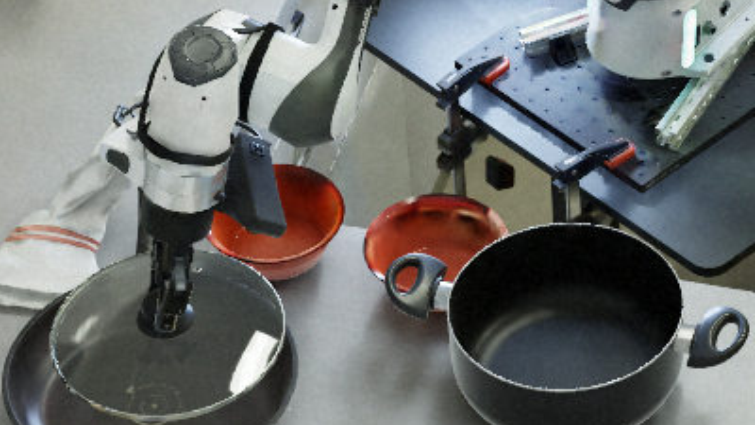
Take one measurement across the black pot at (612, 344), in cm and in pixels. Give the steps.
True size ≈ 25.7 cm
Edges: (460, 387), (648, 243)
Apparent size = √((648 − 460)² + (387 − 243)²) = 237 px
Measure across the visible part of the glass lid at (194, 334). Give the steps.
True size ≈ 24.7 cm
Edges: (49, 340), (284, 331)
Apparent size = √((284 − 49)² + (340 − 331)²) = 235 px
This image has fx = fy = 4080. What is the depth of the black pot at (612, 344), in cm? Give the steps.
Distance from the camera = focal length × true size ÷ apparent size = 4080 × 25.7 ÷ 237 = 442.4 cm
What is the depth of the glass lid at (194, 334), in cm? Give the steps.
Distance from the camera = focal length × true size ÷ apparent size = 4080 × 24.7 ÷ 235 = 428.8 cm
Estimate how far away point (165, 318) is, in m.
4.195
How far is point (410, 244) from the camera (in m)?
4.446
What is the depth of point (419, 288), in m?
4.261
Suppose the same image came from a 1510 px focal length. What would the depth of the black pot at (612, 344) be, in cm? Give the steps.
Distance from the camera = focal length × true size ÷ apparent size = 1510 × 25.7 ÷ 237 = 163.7 cm
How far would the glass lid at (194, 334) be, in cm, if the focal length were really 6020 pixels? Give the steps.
Distance from the camera = focal length × true size ÷ apparent size = 6020 × 24.7 ÷ 235 = 632.7 cm
